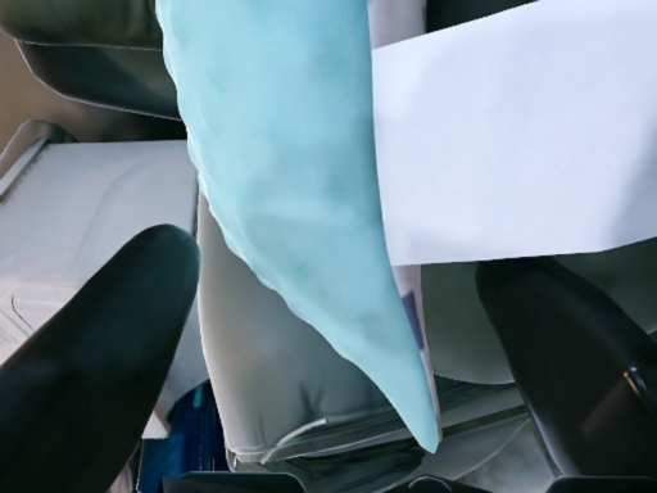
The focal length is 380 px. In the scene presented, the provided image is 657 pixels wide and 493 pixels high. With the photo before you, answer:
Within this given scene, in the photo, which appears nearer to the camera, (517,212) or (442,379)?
(517,212)

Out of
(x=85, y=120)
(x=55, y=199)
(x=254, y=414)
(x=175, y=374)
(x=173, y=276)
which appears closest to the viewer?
(x=173, y=276)

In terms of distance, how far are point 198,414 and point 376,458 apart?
1.095 ft

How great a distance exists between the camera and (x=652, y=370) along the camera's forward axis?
55mm

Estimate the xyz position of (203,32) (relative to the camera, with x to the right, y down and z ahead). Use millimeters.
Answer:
(-28, -49, 87)

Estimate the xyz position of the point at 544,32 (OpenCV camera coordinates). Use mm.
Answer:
(37, -36, 65)

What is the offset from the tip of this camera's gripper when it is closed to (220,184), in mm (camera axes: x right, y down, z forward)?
(-34, -18, 6)

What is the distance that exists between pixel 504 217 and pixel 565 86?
0.079 feet

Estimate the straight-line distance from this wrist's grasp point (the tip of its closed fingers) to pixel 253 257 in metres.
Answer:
0.029

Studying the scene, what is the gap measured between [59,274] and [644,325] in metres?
0.541

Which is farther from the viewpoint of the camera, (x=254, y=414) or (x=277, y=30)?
(x=254, y=414)

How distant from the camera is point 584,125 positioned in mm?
65

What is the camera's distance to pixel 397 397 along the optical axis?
9.5 centimetres

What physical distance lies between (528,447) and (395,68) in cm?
98.5

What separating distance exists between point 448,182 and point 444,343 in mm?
170

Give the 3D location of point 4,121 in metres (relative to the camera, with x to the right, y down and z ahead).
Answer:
(-0.820, -0.317, 0.965)

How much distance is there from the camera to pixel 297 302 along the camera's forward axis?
106 mm

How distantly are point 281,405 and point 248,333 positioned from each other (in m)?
0.062

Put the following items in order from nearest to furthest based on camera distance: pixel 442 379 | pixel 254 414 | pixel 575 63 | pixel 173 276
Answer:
pixel 575 63 < pixel 173 276 < pixel 442 379 < pixel 254 414

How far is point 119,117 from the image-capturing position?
40.57 inches

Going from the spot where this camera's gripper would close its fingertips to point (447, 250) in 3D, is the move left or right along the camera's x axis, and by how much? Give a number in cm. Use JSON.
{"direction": "right", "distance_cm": 2.2}

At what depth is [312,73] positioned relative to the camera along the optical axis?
0.077 m

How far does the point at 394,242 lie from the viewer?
86 millimetres

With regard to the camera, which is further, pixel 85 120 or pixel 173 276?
pixel 85 120

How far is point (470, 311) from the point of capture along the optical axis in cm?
19.5

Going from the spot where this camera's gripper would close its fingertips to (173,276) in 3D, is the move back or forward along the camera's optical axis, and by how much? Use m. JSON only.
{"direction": "back", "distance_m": 0.019}

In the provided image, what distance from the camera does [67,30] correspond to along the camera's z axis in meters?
0.589
